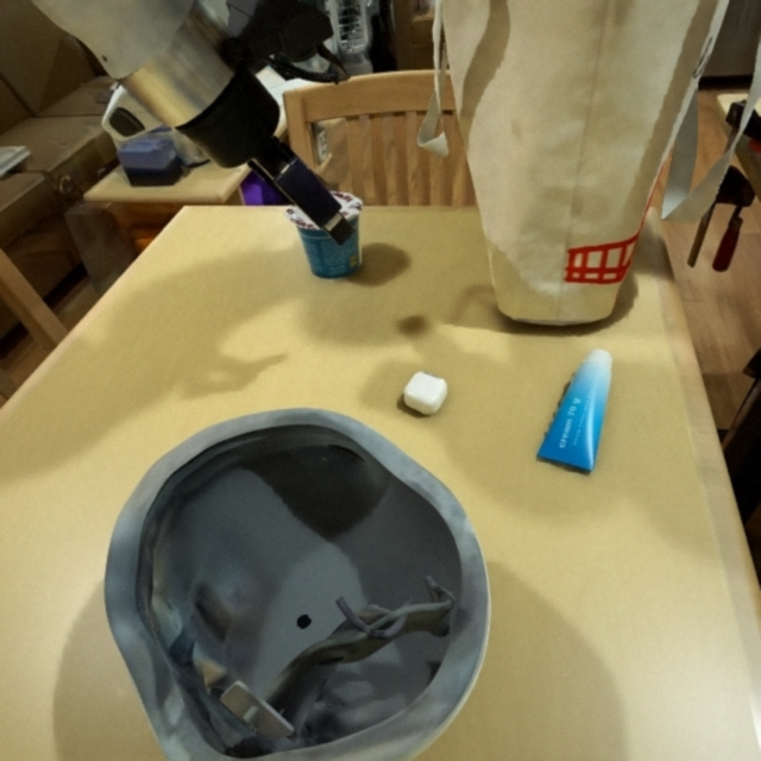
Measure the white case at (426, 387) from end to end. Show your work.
Actual size ≈ 4.2 cm
Edges: (417, 410), (433, 374)
Size in pixels = sqrt((433 - 417)^2 + (410 - 374)^2) = 39 px
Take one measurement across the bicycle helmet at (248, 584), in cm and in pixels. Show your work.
Actual size ≈ 22.3 cm
Edges: (104, 584), (488, 584)
Size in pixels = 488 - 104 = 384 px
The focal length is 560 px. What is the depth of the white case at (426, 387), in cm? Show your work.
Depth = focal length * actual size / size in pixels = 560 * 4.2 / 39 = 60.3 cm
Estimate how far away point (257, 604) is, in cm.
41.0
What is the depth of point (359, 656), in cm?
29.0
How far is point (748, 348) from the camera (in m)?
1.655
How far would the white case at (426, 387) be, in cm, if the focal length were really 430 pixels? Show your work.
Depth = focal length * actual size / size in pixels = 430 * 4.2 / 39 = 46.3 cm
